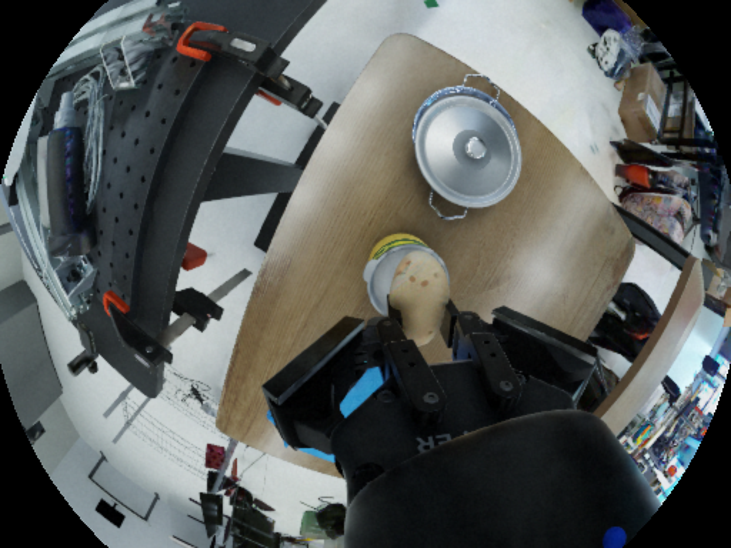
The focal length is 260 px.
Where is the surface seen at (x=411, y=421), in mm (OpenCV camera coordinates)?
(14, 44, 68)

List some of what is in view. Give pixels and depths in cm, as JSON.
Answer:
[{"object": "dark cylinder", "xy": [79, 231], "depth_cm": 13.3}, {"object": "silver pot lid", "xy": [479, 147], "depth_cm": 17.4}, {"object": "beige potato", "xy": [423, 317], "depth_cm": 13.9}]

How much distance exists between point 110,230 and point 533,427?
30.8cm

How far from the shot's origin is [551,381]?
77mm

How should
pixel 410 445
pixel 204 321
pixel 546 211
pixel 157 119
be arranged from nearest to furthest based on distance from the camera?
pixel 410 445 < pixel 157 119 < pixel 546 211 < pixel 204 321

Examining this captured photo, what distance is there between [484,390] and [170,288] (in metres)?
0.258

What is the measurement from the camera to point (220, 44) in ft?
0.303

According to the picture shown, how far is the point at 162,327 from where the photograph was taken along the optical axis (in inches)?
8.18

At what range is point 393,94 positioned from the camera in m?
0.199

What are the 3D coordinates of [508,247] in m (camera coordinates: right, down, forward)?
(0.152, -0.028, 0.244)

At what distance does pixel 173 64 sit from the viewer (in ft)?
0.378

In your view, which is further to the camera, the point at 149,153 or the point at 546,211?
the point at 546,211

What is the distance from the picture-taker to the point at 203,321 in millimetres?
254

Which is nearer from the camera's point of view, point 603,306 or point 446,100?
point 446,100

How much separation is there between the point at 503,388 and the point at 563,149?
0.940 feet

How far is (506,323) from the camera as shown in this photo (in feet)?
0.367

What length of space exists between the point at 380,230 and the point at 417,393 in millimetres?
186

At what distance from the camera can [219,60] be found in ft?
0.422
